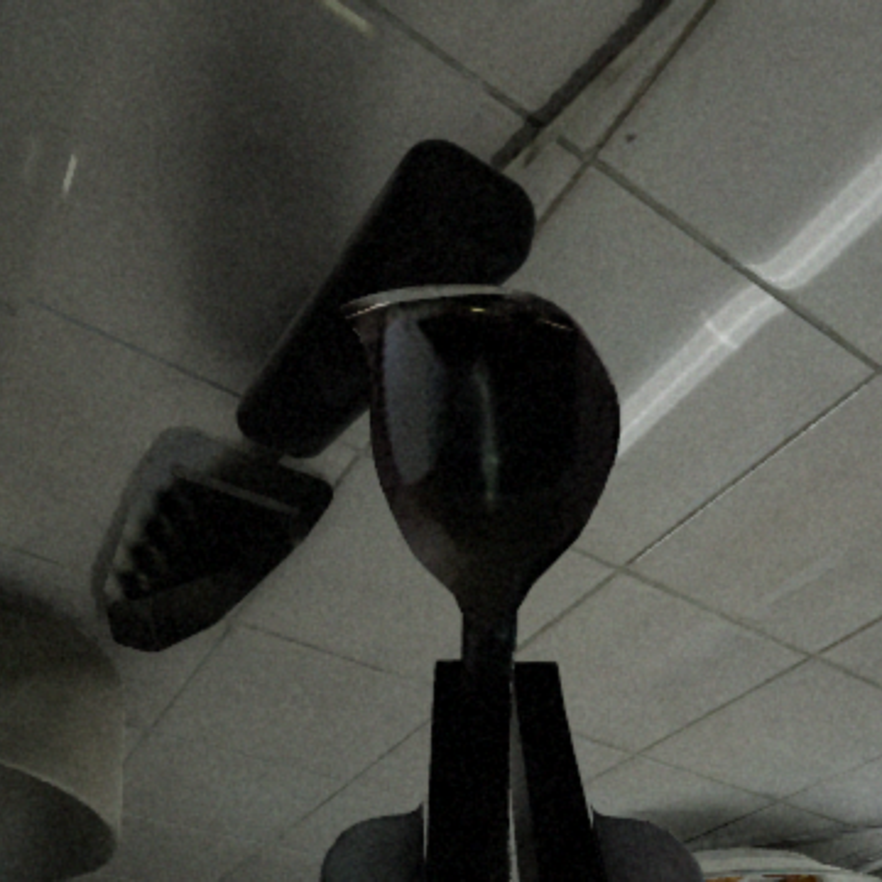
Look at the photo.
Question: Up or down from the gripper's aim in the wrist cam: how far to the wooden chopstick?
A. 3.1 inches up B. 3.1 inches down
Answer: A

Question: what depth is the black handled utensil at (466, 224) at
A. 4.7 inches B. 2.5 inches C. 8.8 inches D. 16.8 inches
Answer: A

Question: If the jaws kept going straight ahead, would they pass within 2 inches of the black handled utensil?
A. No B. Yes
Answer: A

